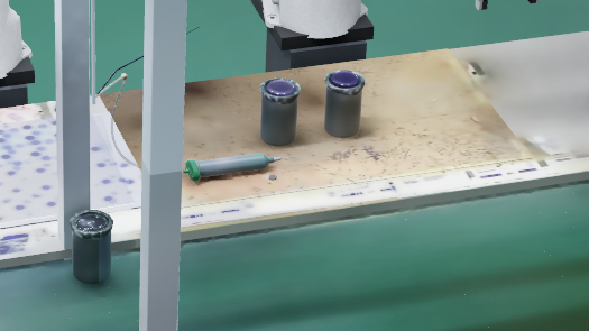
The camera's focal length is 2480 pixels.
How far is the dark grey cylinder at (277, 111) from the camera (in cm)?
399.6
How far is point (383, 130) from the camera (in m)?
4.118
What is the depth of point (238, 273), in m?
3.808
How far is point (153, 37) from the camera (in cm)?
307.5
